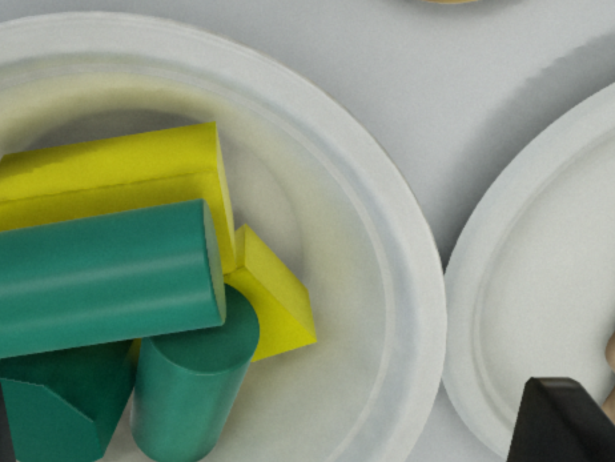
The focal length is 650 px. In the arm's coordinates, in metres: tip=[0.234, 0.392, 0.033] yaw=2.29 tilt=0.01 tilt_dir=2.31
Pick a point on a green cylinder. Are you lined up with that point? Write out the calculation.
Green cylinder: at (109, 284)
Where the gripper would land: (243, 196)
Error right in the picture ≈ -0.029 m
Error up in the picture ≈ 0.003 m
Picture right, in the arm's axes = (cos(yaw), sin(yaw)) = (cos(2.29), sin(2.29)) = (-0.659, 0.752)
Picture up, in the arm's axes = (-sin(yaw), cos(yaw)) = (-0.752, -0.659)
Move = error right * picture right + error up * picture up = -0.029 * (-0.659, 0.752) + 0.003 * (-0.752, -0.659) = (0.017, -0.024) m
Target = tip + move = (0.234, 0.392) + (0.017, -0.024) = (0.251, 0.368) m
Distance to move = sqrt(0.017^2 + (-0.024)^2) = 0.029 m
Lined up (within 0.02 m)? 0.029 >= 0.02, so no
